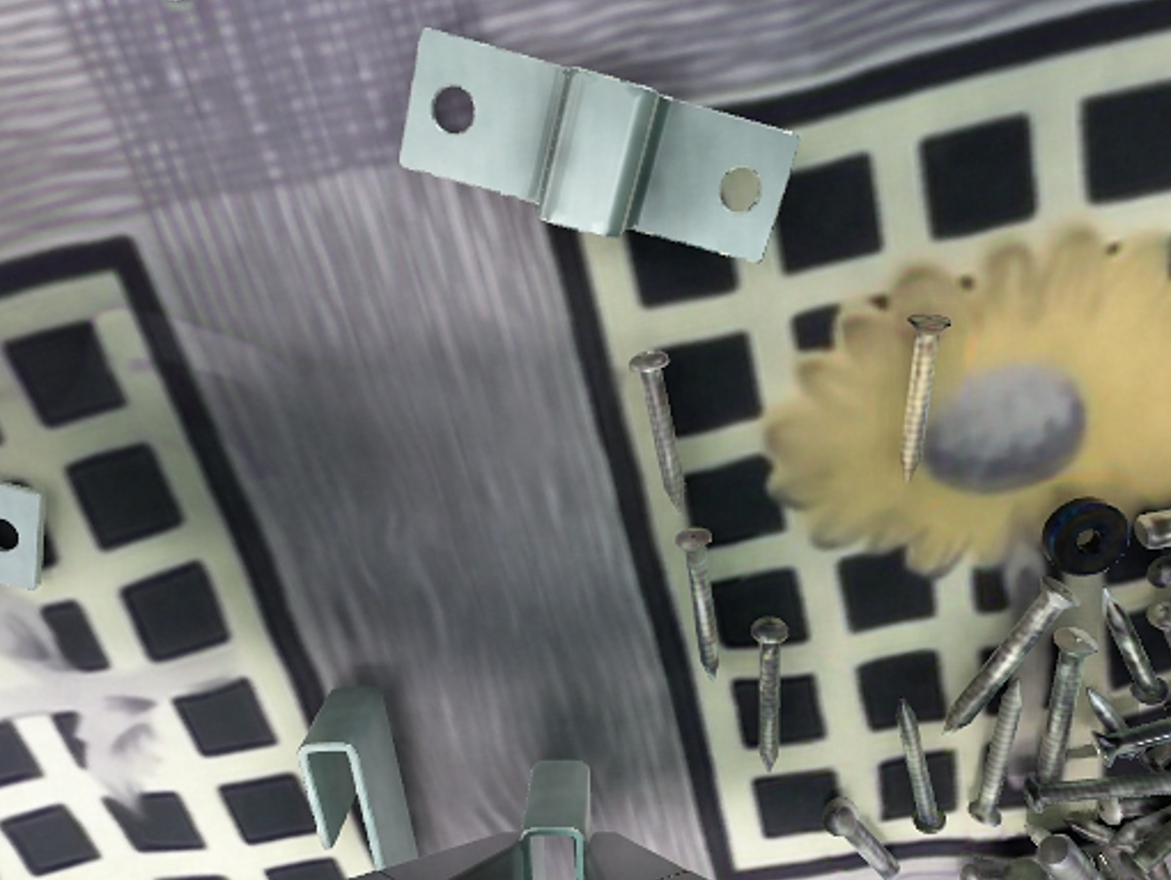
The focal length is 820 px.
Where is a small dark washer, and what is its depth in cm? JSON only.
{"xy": [1098, 545], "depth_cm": 12.1}
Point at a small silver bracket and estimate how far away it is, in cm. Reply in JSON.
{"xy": [584, 182], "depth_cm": 9.2}
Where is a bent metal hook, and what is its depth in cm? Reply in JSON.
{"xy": [570, 798], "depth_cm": 11.8}
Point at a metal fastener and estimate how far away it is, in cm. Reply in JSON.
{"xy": [935, 823], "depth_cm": 13.6}
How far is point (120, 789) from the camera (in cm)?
14.1
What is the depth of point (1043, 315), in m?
0.114
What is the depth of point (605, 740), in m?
0.136
